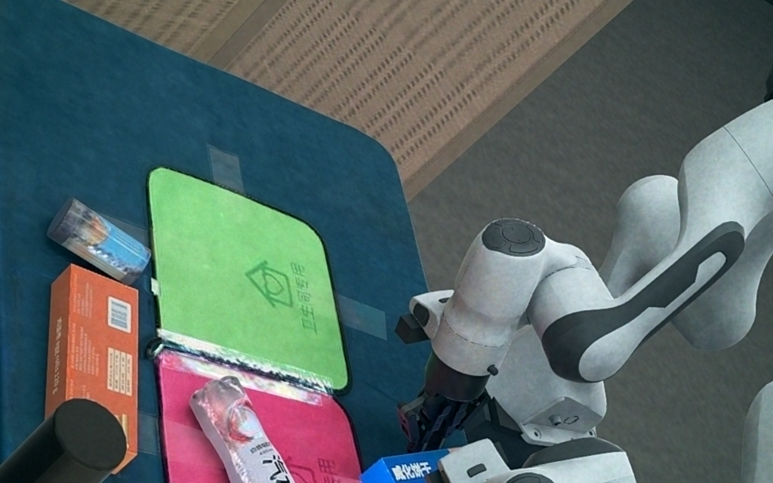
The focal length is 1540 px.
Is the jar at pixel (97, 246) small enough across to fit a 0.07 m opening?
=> yes
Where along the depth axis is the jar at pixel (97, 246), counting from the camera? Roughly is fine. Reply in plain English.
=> Close to 1.8 m.
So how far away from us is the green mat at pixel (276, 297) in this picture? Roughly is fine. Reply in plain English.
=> I'd say 2.0 m.
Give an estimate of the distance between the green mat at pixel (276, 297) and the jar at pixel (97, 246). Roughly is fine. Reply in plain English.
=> 0.3 m or so.
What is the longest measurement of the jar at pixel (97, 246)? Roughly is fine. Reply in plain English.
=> I make the jar at pixel (97, 246) about 0.1 m.
